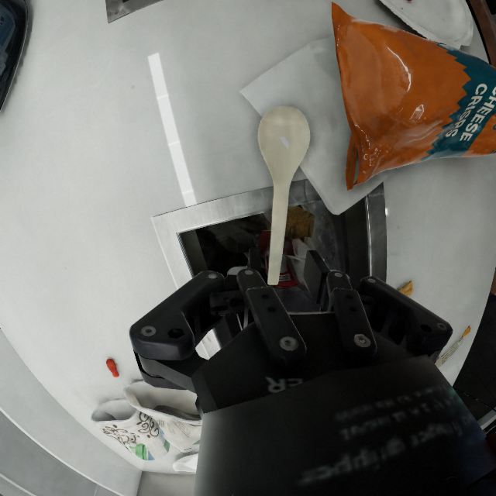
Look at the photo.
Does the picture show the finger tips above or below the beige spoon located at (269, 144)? below
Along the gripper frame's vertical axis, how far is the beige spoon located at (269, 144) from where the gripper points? 81 mm up
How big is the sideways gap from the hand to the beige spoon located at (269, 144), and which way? 9 mm to the left
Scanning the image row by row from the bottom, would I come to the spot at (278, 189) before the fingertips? no
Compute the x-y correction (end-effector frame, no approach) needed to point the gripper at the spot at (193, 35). 64 mm to the left / 172 mm up
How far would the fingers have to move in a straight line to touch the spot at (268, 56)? 152 mm
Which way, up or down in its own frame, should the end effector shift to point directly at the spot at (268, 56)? up
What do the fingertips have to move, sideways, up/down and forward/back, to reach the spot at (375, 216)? 82 mm to the right / 29 mm up / 22 mm forward
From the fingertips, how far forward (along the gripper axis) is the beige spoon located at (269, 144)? 19 mm
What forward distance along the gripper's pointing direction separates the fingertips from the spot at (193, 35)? 23 mm
